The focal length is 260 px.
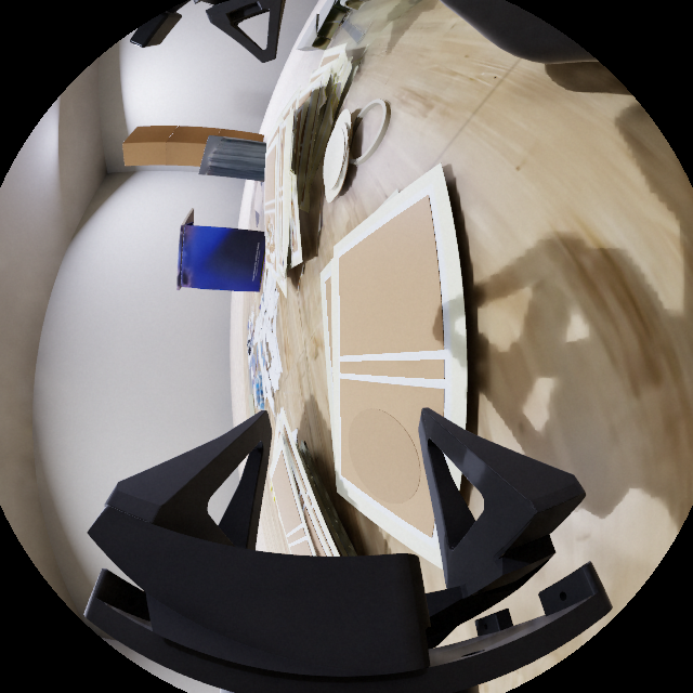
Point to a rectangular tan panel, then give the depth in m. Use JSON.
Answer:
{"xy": [392, 482], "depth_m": 0.174}

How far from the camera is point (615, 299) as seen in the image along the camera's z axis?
6.4 centimetres

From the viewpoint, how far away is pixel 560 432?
0.085 meters

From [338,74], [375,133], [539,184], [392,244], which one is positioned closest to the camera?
[539,184]

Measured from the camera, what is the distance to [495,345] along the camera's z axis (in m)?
0.120

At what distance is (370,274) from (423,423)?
0.136m

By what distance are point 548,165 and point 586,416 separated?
4.67 inches

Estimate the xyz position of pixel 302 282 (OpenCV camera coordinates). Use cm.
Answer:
(-6.8, -10.1, 39.8)

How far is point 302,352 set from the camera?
389mm

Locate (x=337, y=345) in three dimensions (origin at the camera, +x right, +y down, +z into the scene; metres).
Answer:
(-0.009, -0.001, 0.262)

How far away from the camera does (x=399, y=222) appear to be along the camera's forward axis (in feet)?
0.571

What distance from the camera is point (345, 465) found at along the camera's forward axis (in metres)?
0.239

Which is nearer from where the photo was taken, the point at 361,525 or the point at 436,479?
the point at 436,479

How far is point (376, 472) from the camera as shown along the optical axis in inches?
7.59

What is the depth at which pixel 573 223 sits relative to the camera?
7.6 centimetres

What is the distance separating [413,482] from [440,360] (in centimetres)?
8.4

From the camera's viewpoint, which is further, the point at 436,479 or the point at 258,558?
the point at 436,479

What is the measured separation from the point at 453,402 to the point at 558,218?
11.0cm
